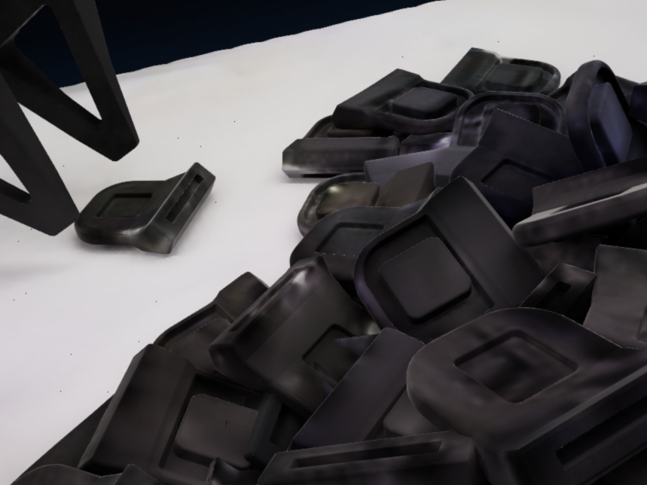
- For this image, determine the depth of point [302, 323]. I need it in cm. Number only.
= 23.6
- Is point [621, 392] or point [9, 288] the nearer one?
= point [621, 392]
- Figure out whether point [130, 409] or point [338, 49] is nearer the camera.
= point [130, 409]
